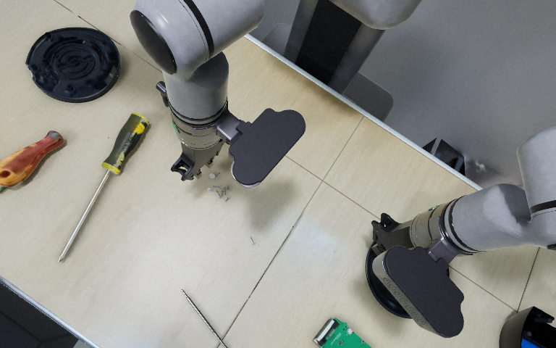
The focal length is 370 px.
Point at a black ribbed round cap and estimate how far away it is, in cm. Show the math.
Position in the image: (64, 53)
Edge pixels: (26, 64), (121, 64)
Apparent size = 121 - 26 = 95 px
Actual size ≈ 15.1 cm
Depth = focal length × actual size / apparent size = 370 × 15.1 / 95 = 58.8 cm
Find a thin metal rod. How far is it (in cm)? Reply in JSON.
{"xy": [216, 334], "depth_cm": 55.2}
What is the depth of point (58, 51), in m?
0.638
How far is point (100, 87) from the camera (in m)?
0.633
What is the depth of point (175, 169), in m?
0.506
